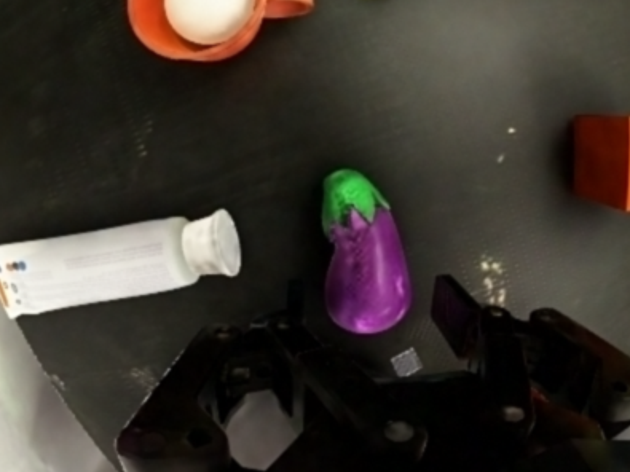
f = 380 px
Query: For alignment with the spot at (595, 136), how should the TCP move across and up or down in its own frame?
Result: right: 12.7 centimeters / up: 7.7 centimeters
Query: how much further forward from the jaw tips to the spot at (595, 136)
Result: about 0.5 centimeters
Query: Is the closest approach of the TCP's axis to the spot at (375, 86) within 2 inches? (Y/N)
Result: N
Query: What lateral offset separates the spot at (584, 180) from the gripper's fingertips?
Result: right: 12.9 centimeters
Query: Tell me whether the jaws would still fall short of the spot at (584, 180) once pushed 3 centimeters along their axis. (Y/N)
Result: N
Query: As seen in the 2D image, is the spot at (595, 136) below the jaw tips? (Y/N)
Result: N
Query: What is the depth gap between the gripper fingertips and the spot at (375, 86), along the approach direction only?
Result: about 2.9 centimeters
